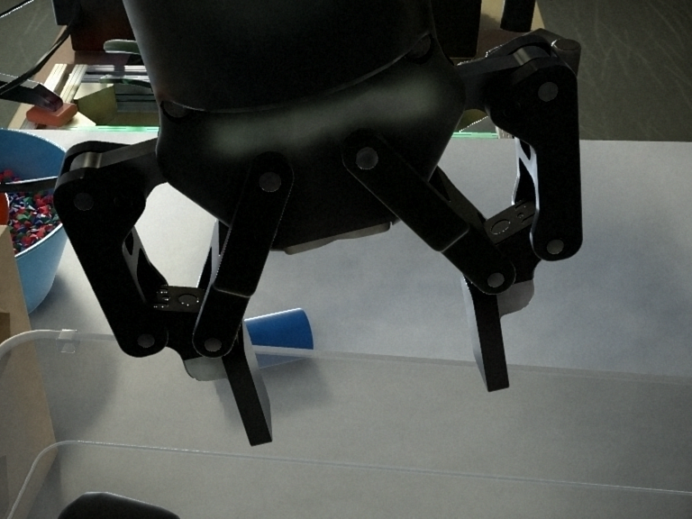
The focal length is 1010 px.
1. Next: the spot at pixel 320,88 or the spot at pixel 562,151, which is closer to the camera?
the spot at pixel 320,88
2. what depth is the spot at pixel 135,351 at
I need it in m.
0.291 meters
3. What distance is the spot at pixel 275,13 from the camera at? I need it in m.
0.220 meters
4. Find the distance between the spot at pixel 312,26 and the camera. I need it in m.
0.223 meters
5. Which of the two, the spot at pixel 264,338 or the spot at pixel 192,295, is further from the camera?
the spot at pixel 264,338
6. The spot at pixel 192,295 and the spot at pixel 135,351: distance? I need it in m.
0.025 meters
